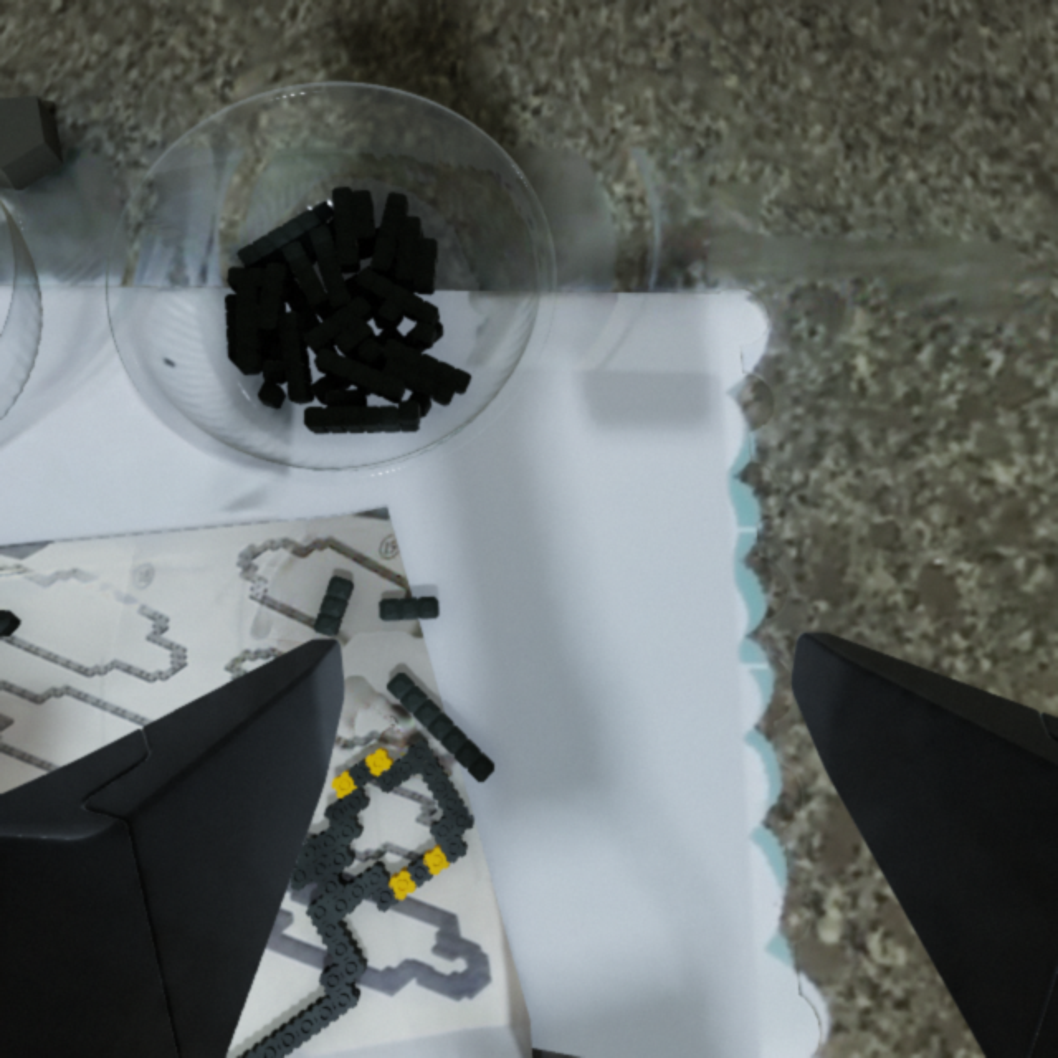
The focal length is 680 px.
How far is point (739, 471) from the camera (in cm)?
29.9
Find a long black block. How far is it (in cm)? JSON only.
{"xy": [357, 308], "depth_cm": 28.7}
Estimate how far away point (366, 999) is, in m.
0.249
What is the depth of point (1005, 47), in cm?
35.4
